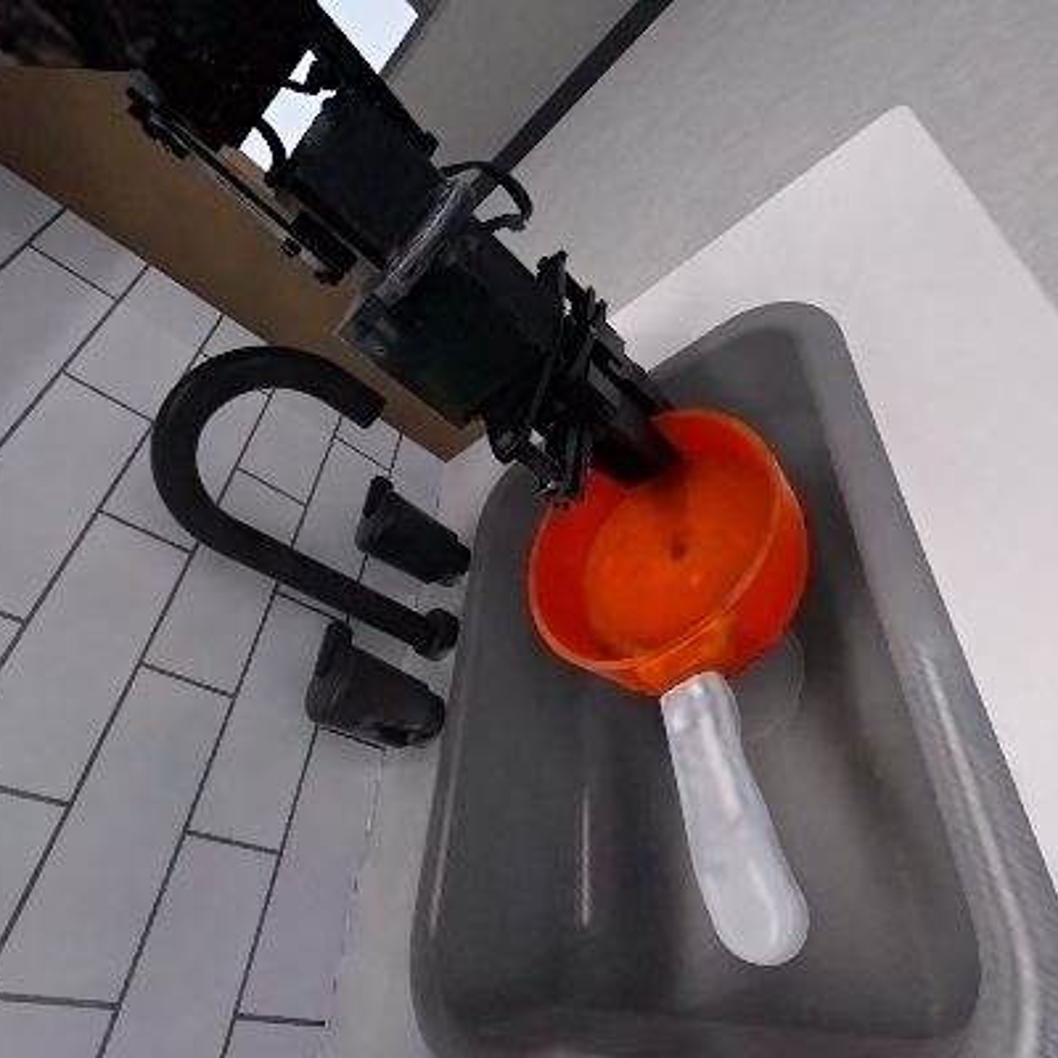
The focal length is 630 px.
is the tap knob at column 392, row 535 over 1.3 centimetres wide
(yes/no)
Yes.
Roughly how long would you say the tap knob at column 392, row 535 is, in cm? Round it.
5 centimetres.
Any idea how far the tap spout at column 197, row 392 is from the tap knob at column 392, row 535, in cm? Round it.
10 centimetres.
